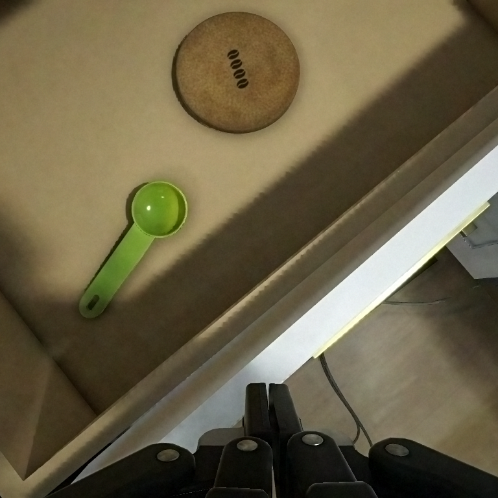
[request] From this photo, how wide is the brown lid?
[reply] 97 millimetres
